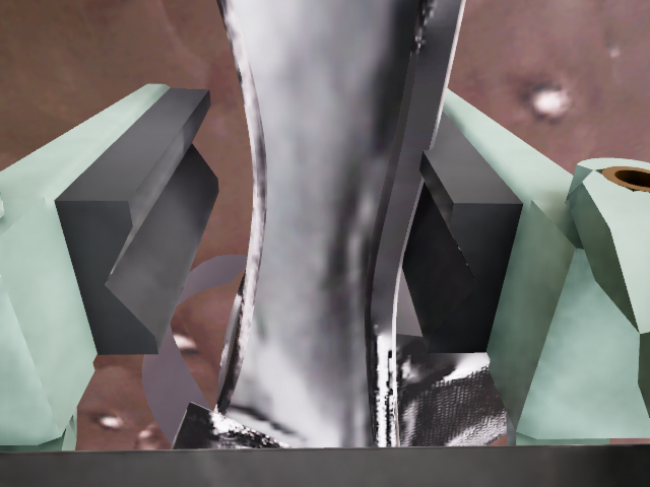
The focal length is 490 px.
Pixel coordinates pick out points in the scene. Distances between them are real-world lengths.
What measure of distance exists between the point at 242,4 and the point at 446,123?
3.6 centimetres

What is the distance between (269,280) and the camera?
0.255 feet

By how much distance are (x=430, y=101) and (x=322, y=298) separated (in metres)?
0.035

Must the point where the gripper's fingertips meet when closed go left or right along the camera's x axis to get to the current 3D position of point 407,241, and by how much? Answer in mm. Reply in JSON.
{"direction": "right", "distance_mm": 18}

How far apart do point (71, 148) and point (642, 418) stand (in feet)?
0.238

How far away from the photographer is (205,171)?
9.8 centimetres

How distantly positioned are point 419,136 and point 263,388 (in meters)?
0.052

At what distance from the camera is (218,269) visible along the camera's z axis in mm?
143

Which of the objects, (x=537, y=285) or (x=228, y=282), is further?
(x=228, y=282)

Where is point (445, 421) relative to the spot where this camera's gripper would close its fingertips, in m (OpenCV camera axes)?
(0.031, 0.058, 0.006)

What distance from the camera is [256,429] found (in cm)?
9.3

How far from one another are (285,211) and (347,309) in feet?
0.072

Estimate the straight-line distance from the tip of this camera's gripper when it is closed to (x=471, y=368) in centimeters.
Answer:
5.7

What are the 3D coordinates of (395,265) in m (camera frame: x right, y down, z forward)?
(0.011, 0.003, 0.079)

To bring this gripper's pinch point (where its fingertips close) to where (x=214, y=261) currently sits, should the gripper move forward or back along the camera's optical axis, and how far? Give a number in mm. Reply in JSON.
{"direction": "forward", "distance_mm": 39}

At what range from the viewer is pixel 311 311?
8.0 cm

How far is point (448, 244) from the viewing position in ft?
0.222

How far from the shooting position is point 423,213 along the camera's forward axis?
7.9 centimetres

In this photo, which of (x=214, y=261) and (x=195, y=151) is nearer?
(x=195, y=151)

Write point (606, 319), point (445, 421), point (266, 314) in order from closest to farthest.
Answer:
point (606, 319) → point (266, 314) → point (445, 421)

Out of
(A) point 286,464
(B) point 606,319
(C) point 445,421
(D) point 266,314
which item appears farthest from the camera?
(C) point 445,421

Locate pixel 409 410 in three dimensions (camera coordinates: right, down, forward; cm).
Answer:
(1.7, 3.4, 10.0)

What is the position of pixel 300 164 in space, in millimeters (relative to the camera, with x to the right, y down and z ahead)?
(-3, -11, 66)

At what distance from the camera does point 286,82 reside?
61 millimetres

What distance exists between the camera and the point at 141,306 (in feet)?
0.198

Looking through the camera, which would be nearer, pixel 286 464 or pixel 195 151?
pixel 286 464
